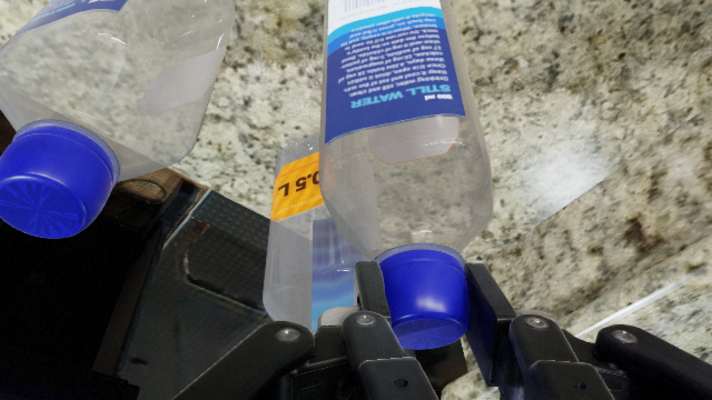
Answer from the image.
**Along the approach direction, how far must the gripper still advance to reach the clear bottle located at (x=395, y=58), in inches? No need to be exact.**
I'd say 2 in.

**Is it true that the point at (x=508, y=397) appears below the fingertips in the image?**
Yes.

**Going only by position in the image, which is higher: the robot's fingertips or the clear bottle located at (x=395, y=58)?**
The clear bottle located at (x=395, y=58) is higher in the image.

